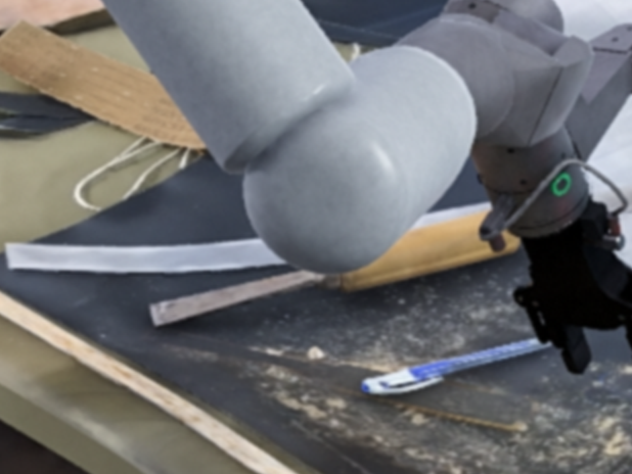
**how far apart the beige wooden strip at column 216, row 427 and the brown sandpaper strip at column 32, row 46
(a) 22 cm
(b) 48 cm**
(b) 48 cm

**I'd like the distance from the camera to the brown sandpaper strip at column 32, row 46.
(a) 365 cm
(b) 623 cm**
(a) 365 cm

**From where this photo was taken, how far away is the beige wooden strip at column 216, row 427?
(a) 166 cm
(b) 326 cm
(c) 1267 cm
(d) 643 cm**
(b) 326 cm

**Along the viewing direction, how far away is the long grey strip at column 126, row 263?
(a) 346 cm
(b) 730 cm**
(a) 346 cm

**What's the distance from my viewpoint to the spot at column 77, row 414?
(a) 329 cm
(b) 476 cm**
(a) 329 cm

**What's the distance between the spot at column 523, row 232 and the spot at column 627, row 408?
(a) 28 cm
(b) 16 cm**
(a) 28 cm

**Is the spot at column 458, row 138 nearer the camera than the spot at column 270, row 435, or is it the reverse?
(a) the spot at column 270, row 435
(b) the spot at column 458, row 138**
(b) the spot at column 458, row 138

